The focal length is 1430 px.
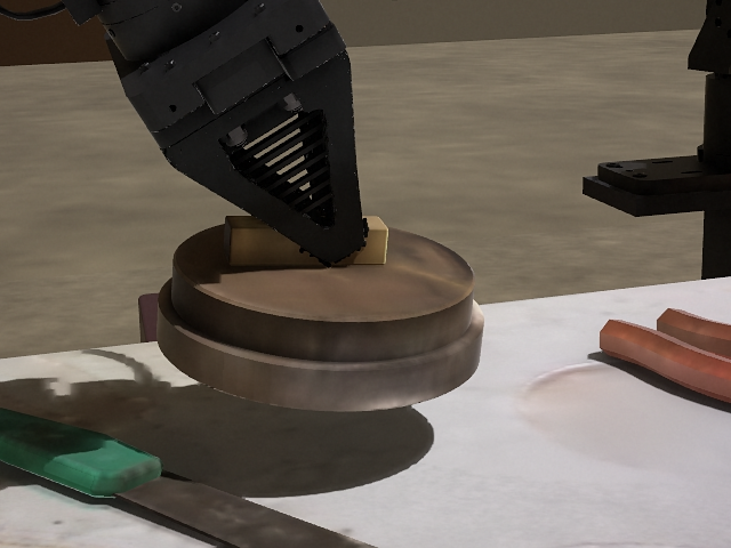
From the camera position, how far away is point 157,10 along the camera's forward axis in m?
0.440

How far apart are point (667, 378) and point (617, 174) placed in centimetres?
37.9

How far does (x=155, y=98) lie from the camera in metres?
0.425

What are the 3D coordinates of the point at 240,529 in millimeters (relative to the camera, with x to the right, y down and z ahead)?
(-39, 80, 448)

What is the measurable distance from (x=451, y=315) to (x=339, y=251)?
48 mm

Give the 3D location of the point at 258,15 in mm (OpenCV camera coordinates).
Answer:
(-32, -78, 428)

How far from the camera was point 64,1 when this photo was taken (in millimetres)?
445

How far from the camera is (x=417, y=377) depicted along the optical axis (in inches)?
18.55

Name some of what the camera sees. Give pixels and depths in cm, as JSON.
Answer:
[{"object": "red handled pliers", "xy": [722, 370], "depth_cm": 55.3}, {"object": "brown round disc", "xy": [259, 279], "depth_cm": 48.7}, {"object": "green handled scraper", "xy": [49, 444], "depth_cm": 50.0}]

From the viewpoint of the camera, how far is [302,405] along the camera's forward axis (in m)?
0.463

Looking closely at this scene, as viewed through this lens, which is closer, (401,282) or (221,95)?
(221,95)

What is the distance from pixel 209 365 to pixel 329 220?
0.068 metres

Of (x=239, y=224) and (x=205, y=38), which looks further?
(x=239, y=224)

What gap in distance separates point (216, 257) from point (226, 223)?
0.043ft

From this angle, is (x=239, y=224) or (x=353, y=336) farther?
(x=239, y=224)

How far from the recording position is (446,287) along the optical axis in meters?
0.495

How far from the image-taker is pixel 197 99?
1.405 feet

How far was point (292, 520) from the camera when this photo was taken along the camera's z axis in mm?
455
